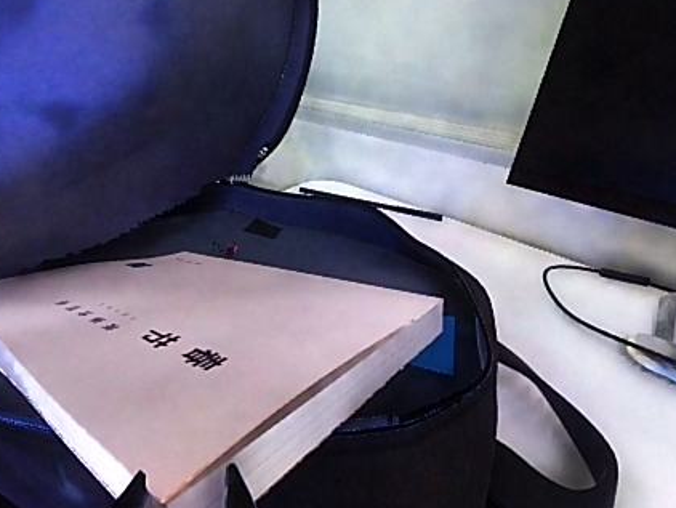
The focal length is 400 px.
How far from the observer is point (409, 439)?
14.3 centimetres

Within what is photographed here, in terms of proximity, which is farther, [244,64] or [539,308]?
[539,308]

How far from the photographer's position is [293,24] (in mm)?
311

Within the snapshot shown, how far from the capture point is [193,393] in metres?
0.109

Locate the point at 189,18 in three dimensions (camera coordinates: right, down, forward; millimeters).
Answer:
(-85, -131, 194)

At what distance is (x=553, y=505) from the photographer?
193mm

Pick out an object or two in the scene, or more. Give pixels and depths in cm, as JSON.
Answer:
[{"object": "book", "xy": [298, 364], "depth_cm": 12.8}]

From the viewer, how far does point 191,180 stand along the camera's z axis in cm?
31.6

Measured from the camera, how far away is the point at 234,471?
0.293 feet

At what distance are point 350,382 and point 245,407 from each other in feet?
0.141

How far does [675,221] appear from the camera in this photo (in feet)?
1.046

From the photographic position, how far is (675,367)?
30.9 centimetres

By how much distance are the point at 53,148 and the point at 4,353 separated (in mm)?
113

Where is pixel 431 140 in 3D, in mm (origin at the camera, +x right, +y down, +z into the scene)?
(95, -135, 477)

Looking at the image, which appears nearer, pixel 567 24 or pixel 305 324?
pixel 305 324

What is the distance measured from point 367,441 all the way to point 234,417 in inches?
2.13

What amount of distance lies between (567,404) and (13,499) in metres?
0.248
